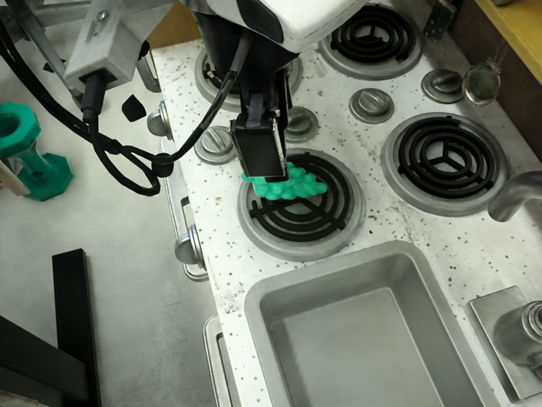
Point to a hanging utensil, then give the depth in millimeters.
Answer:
[479, 92], 514 millimeters

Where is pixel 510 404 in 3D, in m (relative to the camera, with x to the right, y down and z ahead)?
(0.206, 0.172, 0.420)

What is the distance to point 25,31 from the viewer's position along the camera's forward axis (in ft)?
4.38

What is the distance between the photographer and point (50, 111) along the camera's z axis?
33.5 centimetres

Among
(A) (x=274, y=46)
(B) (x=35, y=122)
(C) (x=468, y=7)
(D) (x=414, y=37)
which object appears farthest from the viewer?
(B) (x=35, y=122)

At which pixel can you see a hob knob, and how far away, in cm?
(370, 102), 57.6 cm

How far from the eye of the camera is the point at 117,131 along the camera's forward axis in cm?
130.2

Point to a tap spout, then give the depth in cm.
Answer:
(522,186), 33.2 cm

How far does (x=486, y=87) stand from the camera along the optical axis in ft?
1.66

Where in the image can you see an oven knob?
(156, 119)

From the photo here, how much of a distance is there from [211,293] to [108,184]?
1.302ft

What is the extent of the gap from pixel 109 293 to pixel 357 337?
72.0cm

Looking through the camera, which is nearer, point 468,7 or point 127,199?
point 468,7

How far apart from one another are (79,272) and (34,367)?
35.5 cm

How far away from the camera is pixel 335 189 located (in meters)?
0.51

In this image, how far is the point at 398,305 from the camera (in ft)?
1.75

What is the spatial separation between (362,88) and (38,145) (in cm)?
99.7

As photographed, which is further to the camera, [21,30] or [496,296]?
[21,30]

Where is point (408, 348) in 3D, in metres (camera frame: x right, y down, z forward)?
(0.143, 0.151, 0.509)

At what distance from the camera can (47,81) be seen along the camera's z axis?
4.592 feet

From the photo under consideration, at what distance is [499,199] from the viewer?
35.7 cm
